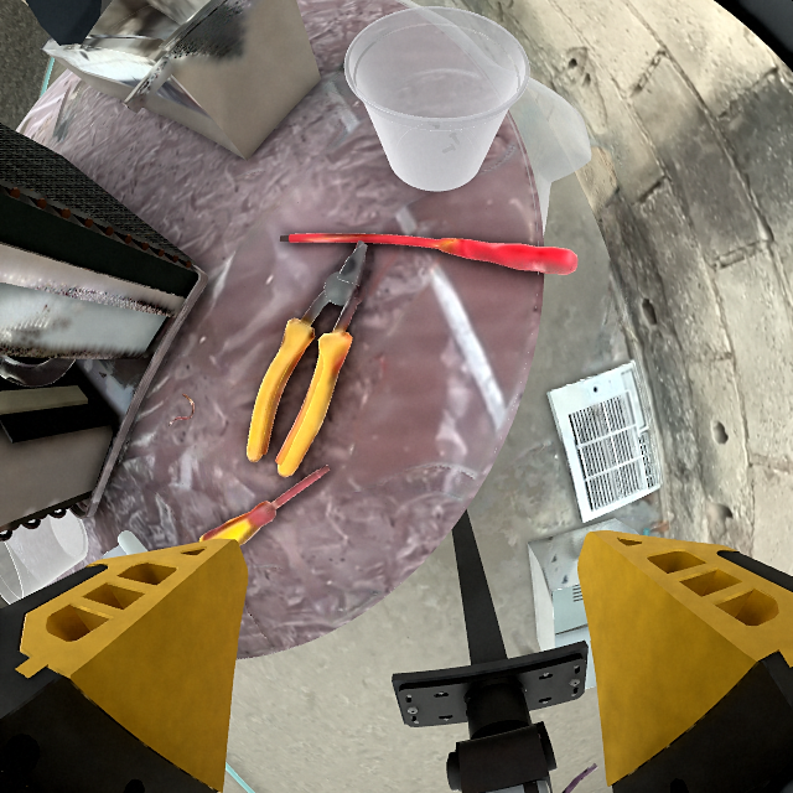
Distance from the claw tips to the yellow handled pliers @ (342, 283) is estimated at 10.1 inches.
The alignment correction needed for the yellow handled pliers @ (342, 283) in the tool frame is 2.1 inches left and 1.6 inches up.
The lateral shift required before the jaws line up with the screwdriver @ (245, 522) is 5.6 inches left.
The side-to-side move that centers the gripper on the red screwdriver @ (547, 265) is 4.4 inches right.
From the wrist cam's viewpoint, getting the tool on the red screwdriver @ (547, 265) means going up.
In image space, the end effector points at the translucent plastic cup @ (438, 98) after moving up.
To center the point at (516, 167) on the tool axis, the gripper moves 3.9 inches right and 5.8 inches up.
